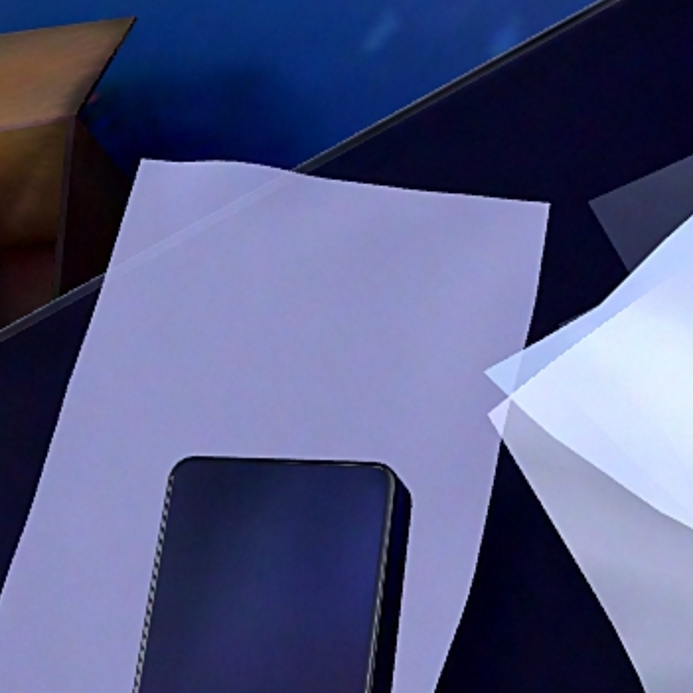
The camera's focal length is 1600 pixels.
point (x=690, y=109) / the black power bank at (x=301, y=650) distance: 190 millimeters
depth of point (x=603, y=626): 409 millimeters
depth to the black power bank at (x=301, y=650): 404 millimeters
farther of point (x=690, y=109) and point (x=283, y=74): Point (x=283, y=74)
point (x=184, y=541) range from camera: 424 millimeters
